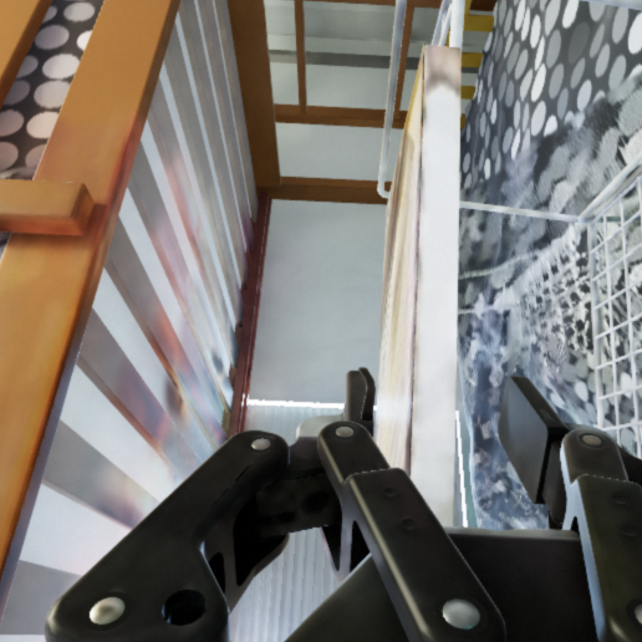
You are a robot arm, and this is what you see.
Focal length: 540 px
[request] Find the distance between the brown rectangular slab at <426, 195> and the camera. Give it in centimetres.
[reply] 18.0
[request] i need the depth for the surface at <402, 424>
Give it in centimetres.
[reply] 17.5
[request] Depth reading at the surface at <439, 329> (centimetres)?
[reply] 16.6
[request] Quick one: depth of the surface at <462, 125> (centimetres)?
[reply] 168.3
